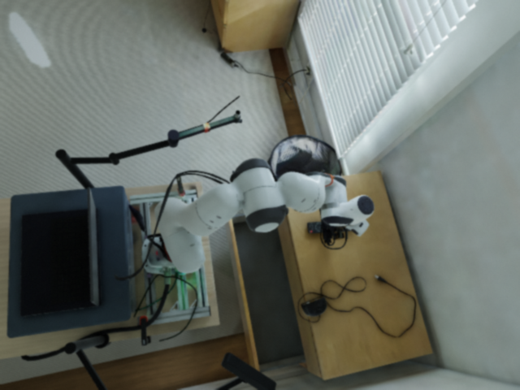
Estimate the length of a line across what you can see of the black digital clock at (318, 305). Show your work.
Physical size ~ 9.7 cm
Opposite edges: (304, 311), (326, 303)
Size in pixels = sqrt((326 - 304)**2 + (311 - 303)**2) = 23 px
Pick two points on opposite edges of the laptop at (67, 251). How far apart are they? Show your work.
Physical size ~ 25.9 cm
Opposite edges: (21, 253), (99, 250)
Size in pixels = sqrt((99 - 21)**2 + (253 - 250)**2) = 78 px
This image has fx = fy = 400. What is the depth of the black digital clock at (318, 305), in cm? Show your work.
Depth = focal length * physical size / size in pixels = 400 * 9.7 / 23 = 168.7 cm
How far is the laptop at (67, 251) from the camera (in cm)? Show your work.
Depth = focal length * physical size / size in pixels = 400 * 25.9 / 78 = 132.8 cm
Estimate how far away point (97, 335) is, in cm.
150.7
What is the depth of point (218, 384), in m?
2.141
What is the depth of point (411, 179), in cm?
166.0
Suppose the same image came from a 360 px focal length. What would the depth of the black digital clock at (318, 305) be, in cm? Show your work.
Depth = focal length * physical size / size in pixels = 360 * 9.7 / 23 = 151.8 cm
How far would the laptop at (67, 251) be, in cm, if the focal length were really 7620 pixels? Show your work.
Depth = focal length * physical size / size in pixels = 7620 * 25.9 / 78 = 2530.2 cm
